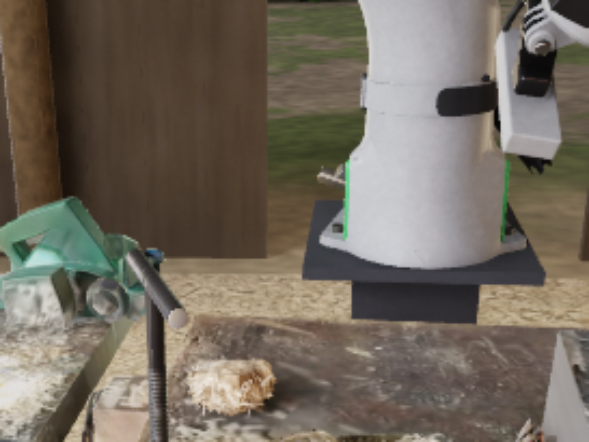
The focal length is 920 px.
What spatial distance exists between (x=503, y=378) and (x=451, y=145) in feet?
0.777

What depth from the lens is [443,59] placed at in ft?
2.675

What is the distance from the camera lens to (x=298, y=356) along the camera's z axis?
70.6 cm

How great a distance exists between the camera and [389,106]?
0.840 meters

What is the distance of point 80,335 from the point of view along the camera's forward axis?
3.341 feet

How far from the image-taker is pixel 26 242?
3.771 feet

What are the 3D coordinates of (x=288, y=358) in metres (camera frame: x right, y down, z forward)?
(-0.005, 0.105, 0.702)

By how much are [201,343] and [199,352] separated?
0.017m

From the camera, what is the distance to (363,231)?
0.877 m

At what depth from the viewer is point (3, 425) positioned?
811mm

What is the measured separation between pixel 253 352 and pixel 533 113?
1.085 feet

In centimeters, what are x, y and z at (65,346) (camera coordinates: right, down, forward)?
(-25.1, 13.7, 98.9)

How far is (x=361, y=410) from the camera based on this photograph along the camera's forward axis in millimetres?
624

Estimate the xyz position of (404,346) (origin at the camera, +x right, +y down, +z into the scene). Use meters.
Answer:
(0.084, 0.098, 0.729)

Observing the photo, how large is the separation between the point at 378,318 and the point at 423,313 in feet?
0.140

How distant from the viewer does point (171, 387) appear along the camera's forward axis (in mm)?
652
